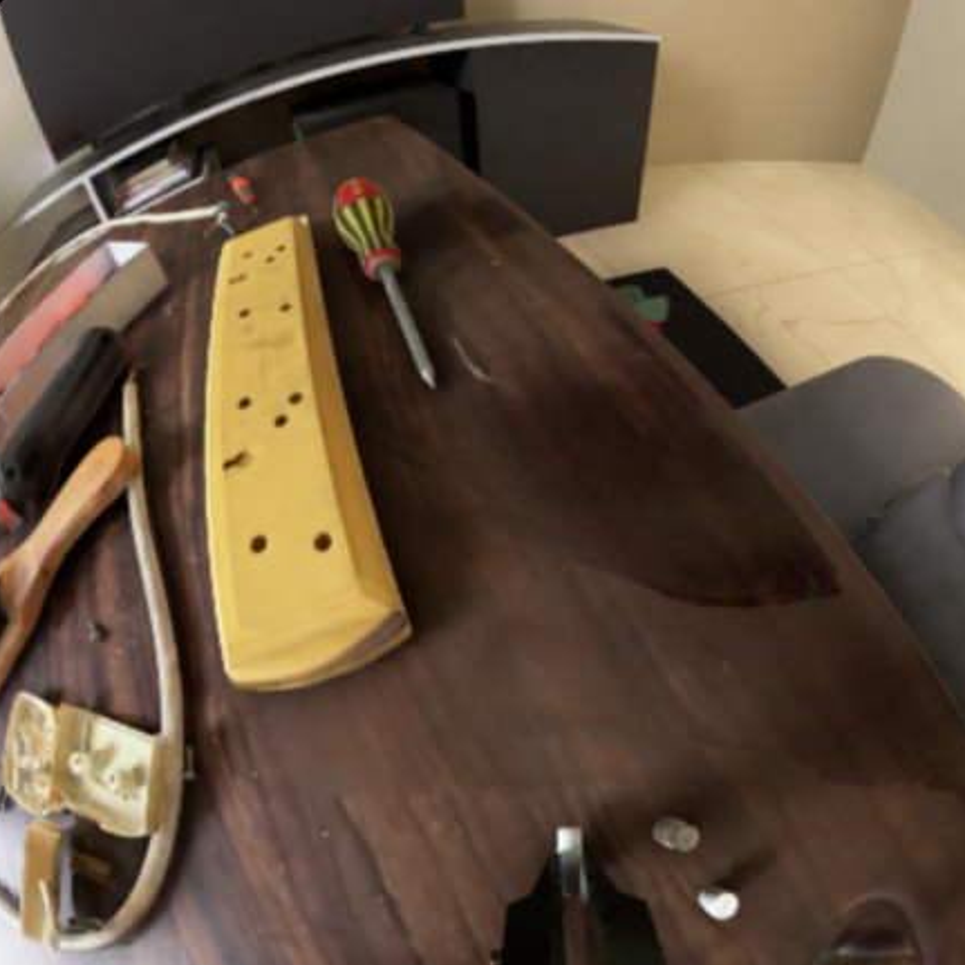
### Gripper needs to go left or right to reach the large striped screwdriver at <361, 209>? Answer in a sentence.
The lateral correction needed for the large striped screwdriver at <361, 209> is to the left.

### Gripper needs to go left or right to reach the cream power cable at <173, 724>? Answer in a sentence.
The lateral correction needed for the cream power cable at <173, 724> is to the left.

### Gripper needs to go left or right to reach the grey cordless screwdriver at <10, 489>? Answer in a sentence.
The lateral correction needed for the grey cordless screwdriver at <10, 489> is to the left.

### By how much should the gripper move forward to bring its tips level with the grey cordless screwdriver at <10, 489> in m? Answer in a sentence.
Along where the gripper points, the separation between its tips and the grey cordless screwdriver at <10, 489> is 0.017 m.

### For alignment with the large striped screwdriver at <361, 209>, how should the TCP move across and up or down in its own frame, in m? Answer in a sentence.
To center the large striped screwdriver at <361, 209> on the tool axis, the gripper moves 0.113 m to the left and 0.281 m up.

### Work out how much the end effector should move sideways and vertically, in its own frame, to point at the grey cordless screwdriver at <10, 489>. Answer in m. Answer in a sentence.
To center the grey cordless screwdriver at <10, 489> on the tool axis, the gripper moves 0.267 m to the left and 0.109 m up.

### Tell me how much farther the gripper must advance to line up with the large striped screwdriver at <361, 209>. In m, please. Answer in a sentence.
Projected onto the approach axis, the distance from the fingertips to the large striped screwdriver at <361, 209> comes to 0.098 m.

